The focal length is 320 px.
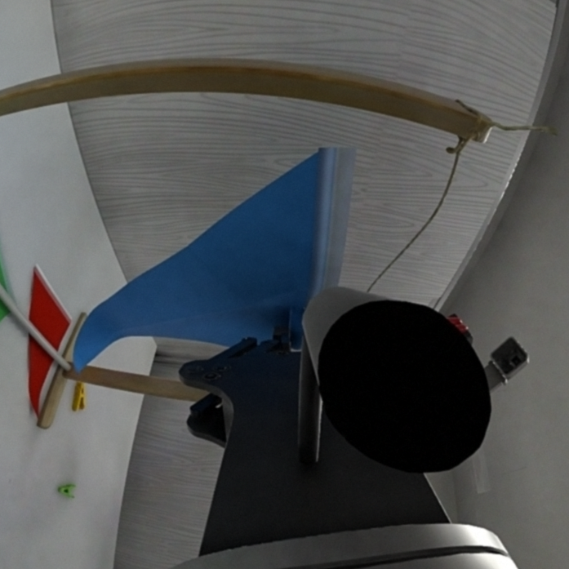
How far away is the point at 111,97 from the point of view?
1.239ft

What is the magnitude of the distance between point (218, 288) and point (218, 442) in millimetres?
70

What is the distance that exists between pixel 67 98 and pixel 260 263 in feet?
0.444

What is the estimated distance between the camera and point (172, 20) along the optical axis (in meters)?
0.301

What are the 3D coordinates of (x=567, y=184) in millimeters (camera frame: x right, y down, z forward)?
(1600, -562, 1208)

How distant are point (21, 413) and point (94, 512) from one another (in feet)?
1.054

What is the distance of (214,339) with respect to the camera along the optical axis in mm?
194

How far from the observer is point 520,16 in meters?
0.235

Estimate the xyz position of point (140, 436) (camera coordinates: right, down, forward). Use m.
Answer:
(-0.414, 0.440, 0.775)

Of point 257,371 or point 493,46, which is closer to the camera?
point 257,371

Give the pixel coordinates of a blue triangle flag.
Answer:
(295, 228)

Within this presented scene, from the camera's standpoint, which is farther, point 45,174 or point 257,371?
point 45,174

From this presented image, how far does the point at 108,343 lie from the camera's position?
197 millimetres

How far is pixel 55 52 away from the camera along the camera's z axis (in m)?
0.297

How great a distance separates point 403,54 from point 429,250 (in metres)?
0.367

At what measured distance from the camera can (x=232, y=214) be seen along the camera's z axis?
112 mm

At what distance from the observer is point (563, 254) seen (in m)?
1.286

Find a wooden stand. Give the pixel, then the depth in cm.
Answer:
(393, 94), 11.7 cm

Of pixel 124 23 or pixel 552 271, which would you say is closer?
pixel 124 23
